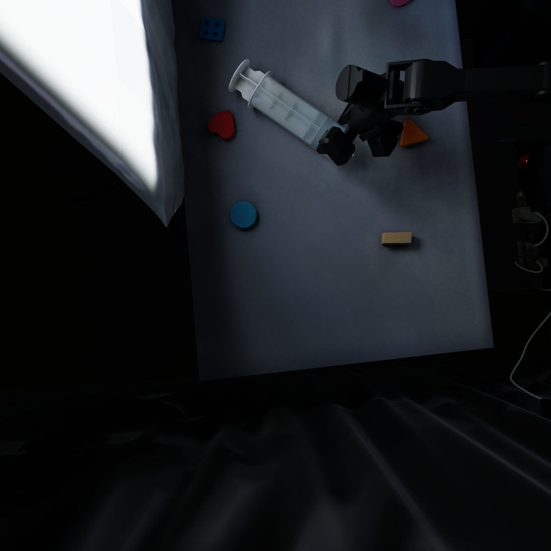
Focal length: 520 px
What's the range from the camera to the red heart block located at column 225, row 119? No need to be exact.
~109 cm
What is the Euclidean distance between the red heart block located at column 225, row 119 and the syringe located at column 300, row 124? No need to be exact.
~16 cm
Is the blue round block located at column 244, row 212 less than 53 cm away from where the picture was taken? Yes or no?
no
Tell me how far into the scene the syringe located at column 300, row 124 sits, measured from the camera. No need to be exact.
~104 cm
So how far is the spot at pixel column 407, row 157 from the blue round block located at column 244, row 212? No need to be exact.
~36 cm
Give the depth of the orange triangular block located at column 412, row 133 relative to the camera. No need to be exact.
~109 cm
